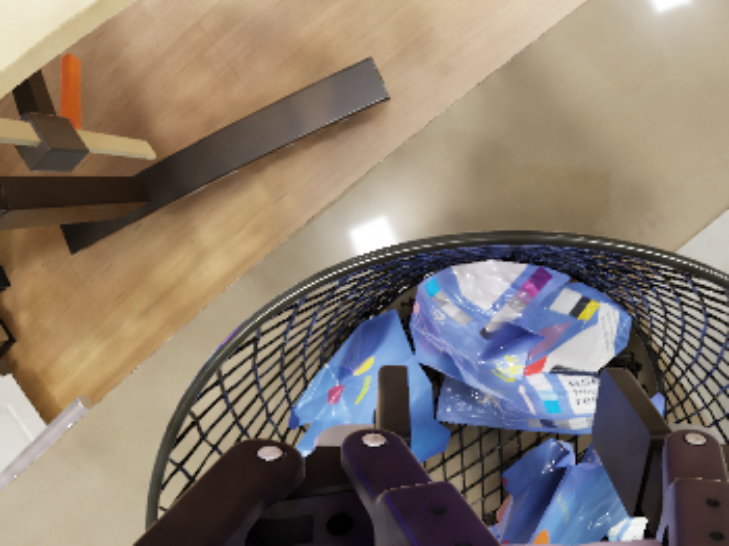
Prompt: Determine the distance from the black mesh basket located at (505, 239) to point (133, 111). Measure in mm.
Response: 1232mm

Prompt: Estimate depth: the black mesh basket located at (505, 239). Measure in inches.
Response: 5.3in

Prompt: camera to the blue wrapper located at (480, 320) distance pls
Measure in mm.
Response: 195mm

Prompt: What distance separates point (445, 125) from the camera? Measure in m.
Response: 0.241m

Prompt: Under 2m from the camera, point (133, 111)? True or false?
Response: True

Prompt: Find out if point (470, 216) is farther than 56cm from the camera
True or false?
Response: False

